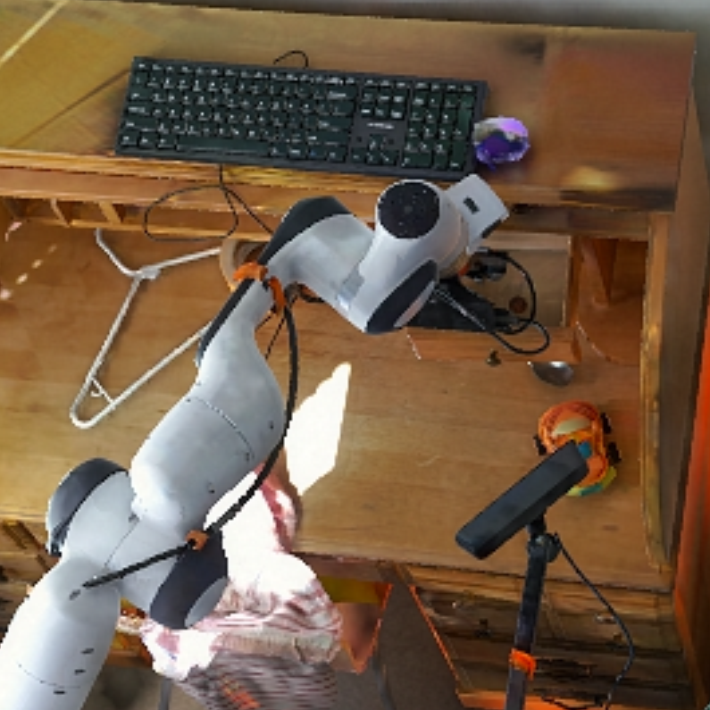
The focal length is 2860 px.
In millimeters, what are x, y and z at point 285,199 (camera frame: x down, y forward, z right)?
(-190, 3494, -85)

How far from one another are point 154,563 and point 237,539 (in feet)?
2.126

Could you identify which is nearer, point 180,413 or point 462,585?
point 180,413

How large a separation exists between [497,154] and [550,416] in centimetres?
43.1

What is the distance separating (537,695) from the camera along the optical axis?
13.809 ft

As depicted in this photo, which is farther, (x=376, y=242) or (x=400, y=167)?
(x=400, y=167)

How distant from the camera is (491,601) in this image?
12.594 feet

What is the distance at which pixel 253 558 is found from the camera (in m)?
3.714

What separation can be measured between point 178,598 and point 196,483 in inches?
5.01

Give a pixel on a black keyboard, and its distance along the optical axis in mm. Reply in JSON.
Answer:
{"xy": [247, 111], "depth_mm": 3468}

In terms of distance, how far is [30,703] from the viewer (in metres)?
3.113

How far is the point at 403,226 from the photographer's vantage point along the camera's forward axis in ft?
10.304

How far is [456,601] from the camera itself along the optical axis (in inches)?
147.45

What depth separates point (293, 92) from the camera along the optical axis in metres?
3.462

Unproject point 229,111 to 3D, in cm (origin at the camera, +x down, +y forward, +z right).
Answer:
(-29.7, 347.6, -15.3)

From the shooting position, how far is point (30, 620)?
307.9 cm

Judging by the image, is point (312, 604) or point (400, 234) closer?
point (400, 234)

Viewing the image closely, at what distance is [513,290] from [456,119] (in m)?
0.296
